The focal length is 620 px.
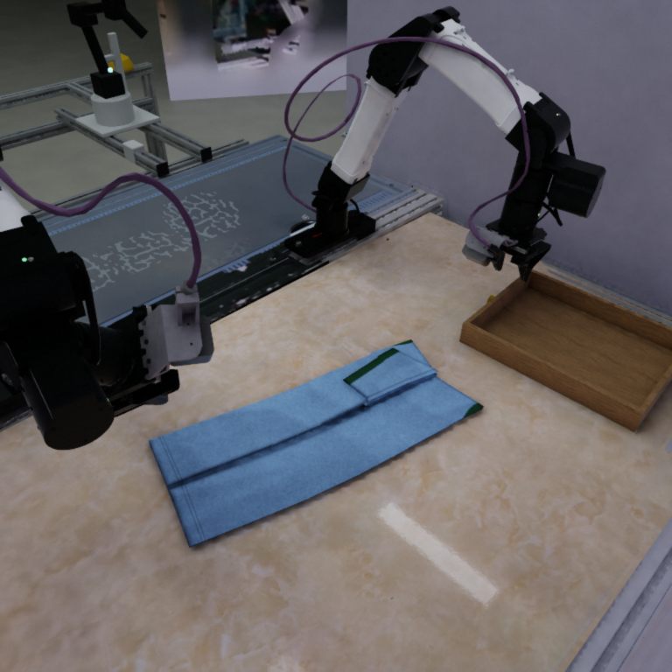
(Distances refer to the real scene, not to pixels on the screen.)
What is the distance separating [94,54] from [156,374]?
4.173ft

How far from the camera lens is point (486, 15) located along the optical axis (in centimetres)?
113.1

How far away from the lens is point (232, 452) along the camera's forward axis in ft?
2.676

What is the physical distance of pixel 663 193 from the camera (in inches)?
41.27

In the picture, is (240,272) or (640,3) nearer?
(640,3)

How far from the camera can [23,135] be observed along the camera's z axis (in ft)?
5.501

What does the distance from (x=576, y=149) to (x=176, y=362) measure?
88.1 centimetres

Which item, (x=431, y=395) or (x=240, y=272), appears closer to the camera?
(x=431, y=395)

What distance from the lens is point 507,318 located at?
3.489ft

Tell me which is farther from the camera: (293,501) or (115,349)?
(293,501)

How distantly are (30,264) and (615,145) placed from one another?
3.191 feet

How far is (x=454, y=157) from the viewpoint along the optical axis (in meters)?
1.324

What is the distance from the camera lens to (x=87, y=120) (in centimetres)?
163.5

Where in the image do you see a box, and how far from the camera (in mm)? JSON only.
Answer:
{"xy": [622, 346], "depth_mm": 1011}

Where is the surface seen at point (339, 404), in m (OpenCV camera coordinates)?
(0.006, 0.098, 0.883)

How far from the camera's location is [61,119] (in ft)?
5.669

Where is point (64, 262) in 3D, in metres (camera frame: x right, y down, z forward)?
(-0.221, -0.060, 0.500)

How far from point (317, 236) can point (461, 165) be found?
1.198ft
